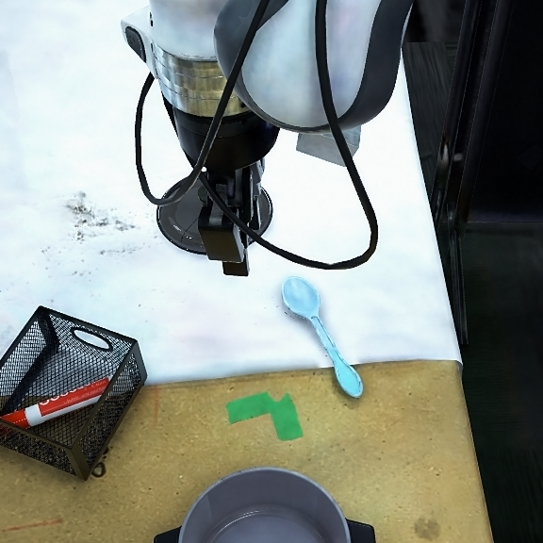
How much jaw opening does the black mesh basket require (cm)? -> 11.4
How far does the black mesh basket lie from the point of view of this shot (cm)? -> 79.7
